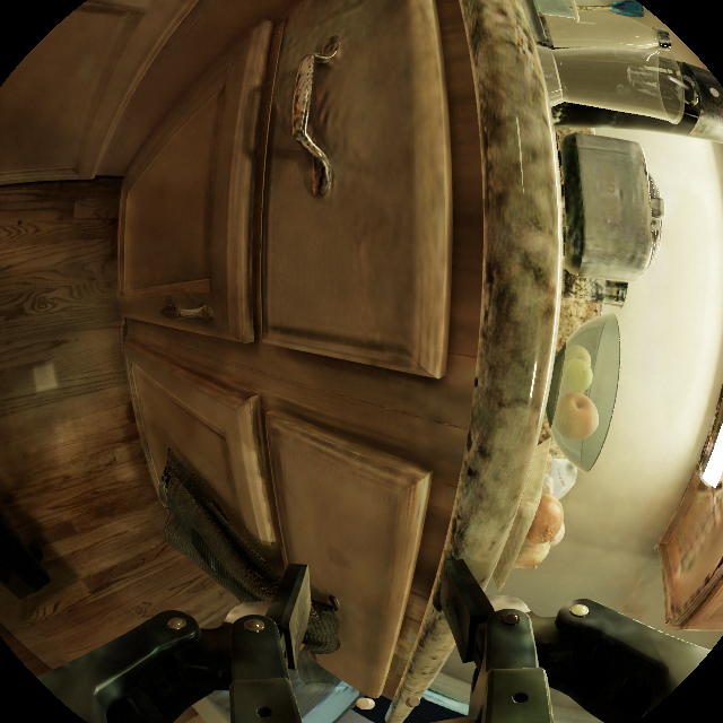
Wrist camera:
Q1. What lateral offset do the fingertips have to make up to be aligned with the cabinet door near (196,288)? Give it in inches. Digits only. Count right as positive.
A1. -6.7

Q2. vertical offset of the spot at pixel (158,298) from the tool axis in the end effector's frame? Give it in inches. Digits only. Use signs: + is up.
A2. +7.7

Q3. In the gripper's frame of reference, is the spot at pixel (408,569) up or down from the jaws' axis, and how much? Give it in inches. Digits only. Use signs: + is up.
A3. -2.1

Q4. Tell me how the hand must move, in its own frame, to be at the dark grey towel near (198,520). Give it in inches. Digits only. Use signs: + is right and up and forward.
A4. -8.2, -3.4, +9.1

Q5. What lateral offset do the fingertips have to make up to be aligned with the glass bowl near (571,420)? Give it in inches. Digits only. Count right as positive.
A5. +12.4

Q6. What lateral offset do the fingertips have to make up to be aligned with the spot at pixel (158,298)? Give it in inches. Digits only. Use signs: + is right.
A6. -10.7

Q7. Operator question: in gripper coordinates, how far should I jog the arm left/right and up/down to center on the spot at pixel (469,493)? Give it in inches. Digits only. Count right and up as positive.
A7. +1.6, +1.1

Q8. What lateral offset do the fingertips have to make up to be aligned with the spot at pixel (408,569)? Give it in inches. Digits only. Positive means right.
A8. +1.1

